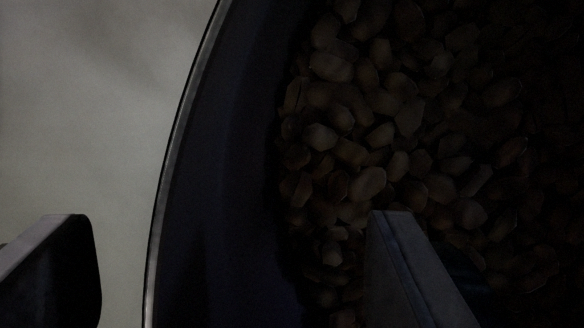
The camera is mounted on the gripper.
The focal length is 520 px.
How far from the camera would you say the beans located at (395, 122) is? 16 centimetres.
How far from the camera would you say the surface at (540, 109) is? 16 centimetres.
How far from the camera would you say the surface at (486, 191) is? 16 centimetres.
